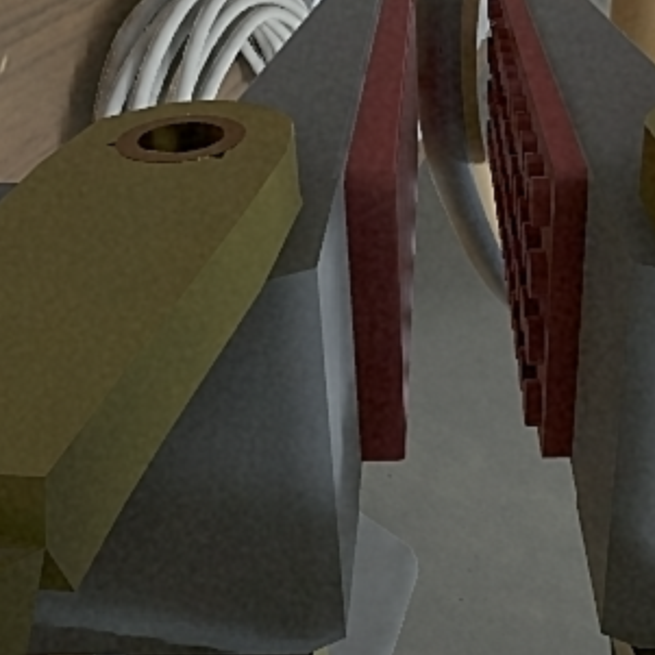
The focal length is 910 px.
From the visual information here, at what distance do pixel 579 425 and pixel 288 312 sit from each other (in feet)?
0.081

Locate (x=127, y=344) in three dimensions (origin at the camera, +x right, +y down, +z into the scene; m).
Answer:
(-0.006, 0.000, 0.029)

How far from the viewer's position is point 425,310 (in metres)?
1.252

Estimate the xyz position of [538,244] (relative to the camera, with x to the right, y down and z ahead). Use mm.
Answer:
(14, -5, 59)

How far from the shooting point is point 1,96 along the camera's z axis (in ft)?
0.890

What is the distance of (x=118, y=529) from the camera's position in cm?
5.0

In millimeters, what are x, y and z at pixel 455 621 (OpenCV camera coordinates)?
(215, 473, 1571)

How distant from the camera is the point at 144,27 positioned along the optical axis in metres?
0.308

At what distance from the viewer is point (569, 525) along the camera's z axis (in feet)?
4.524

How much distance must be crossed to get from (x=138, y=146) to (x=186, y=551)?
2.1 cm

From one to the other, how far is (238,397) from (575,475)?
27 millimetres

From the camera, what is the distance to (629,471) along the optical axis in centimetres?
4.6

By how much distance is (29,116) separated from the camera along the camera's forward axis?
0.932ft

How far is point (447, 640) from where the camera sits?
63.13 inches

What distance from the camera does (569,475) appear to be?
132.7 cm
